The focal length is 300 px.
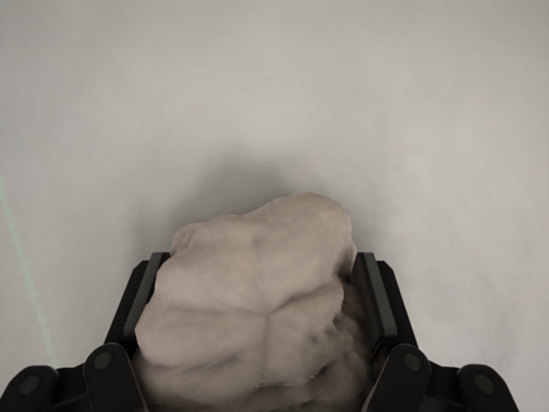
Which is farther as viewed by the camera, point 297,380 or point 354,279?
point 354,279

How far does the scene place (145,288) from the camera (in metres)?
0.112

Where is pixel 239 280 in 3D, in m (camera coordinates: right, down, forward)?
(-0.011, 0.024, 0.097)

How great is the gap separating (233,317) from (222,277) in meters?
0.013

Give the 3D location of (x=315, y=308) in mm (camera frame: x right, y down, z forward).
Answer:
(13, 34, 100)

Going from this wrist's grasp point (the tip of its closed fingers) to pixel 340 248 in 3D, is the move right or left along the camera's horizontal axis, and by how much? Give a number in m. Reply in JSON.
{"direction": "right", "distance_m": 0.031}

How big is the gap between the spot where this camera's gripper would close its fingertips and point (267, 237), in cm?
3.4

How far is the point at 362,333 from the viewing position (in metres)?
0.111

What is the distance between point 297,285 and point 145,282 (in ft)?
0.188

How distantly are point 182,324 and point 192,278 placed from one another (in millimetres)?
14

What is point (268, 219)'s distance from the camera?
0.113m

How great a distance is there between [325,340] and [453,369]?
3.9 centimetres

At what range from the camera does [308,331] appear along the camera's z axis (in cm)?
9.9

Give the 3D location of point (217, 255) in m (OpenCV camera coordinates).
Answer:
(-0.018, 0.016, 0.098)

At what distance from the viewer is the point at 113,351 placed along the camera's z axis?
9.4 cm

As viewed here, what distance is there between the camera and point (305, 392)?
0.321 feet

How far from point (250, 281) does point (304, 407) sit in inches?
1.81

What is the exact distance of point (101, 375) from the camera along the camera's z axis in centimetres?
8.8

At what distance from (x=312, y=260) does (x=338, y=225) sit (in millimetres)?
18

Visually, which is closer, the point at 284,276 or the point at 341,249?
the point at 284,276

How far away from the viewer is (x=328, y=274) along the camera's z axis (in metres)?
0.110

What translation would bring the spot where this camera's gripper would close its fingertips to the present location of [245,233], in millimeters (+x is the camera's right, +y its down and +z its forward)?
(-5, -10, -33)

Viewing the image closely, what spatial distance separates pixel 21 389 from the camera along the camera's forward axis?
0.280 feet
